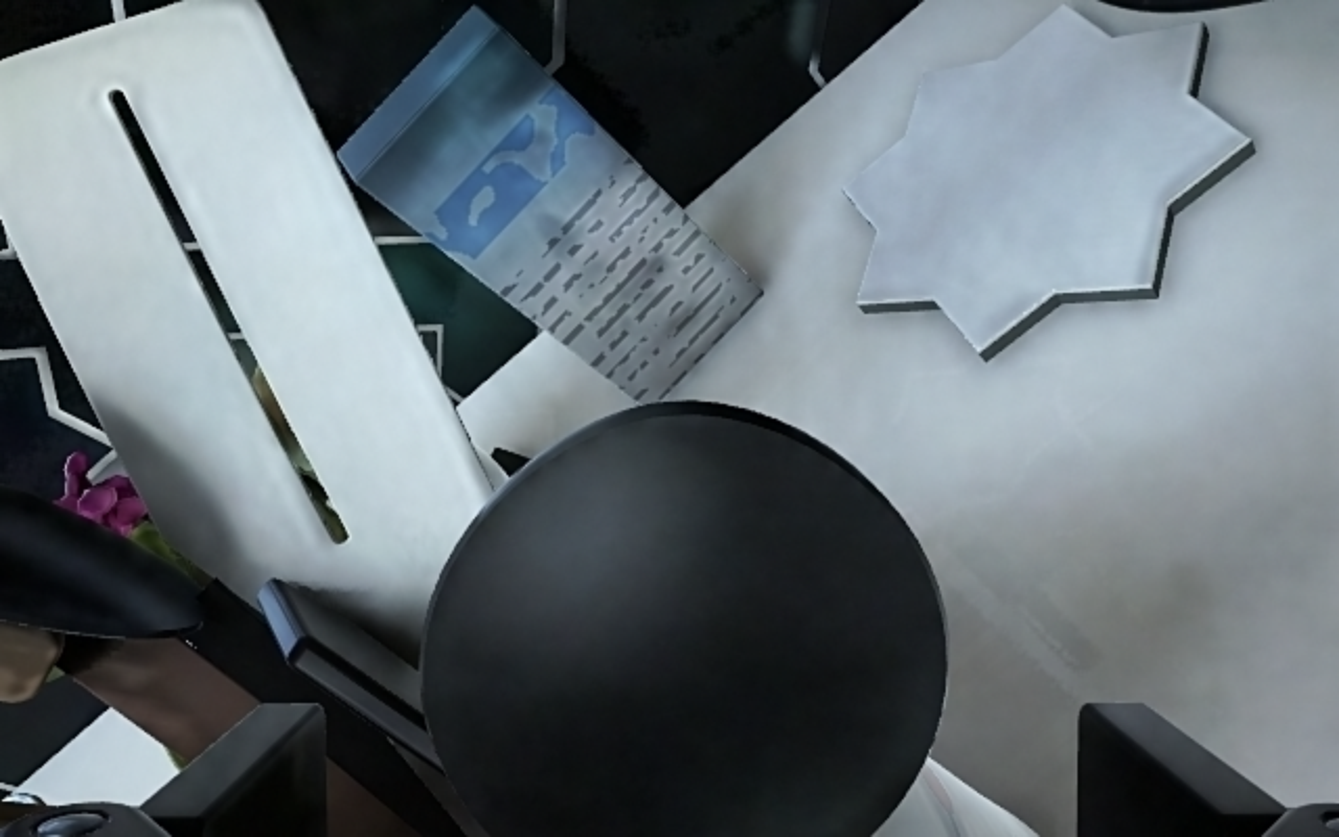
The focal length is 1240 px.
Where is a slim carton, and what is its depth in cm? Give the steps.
Location: (578, 270)
Edge pixels: (487, 285), (621, 147)
Size in pixels = √((621 - 487)² + (285 - 147)²) = 192 px
Actual size ≈ 6.6 cm
Distance from the camera = focal length · actual size / size in pixels = 1240 · 6.6 / 192 = 42.6 cm
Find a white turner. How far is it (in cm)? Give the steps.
Location: (377, 459)
Edge pixels: (98, 418), (393, 277)
Size in pixels = √((393 - 98)² + (418 - 277)²) = 327 px
Actual size ≈ 6.6 cm
Distance from the camera = focal length · actual size / size in pixels = 1240 · 6.6 / 327 = 25.0 cm
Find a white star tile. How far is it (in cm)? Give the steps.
Location: (1015, 176)
Edge pixels: (872, 246), (1211, 110)
Size in pixels = √((1211 - 872)² + (246 - 110)²) = 365 px
Actual size ≈ 12.1 cm
Distance from the camera = focal length · actual size / size in pixels = 1240 · 12.1 / 365 = 41.1 cm
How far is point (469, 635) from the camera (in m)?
0.14
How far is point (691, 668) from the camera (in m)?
0.16
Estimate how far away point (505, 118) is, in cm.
40.0
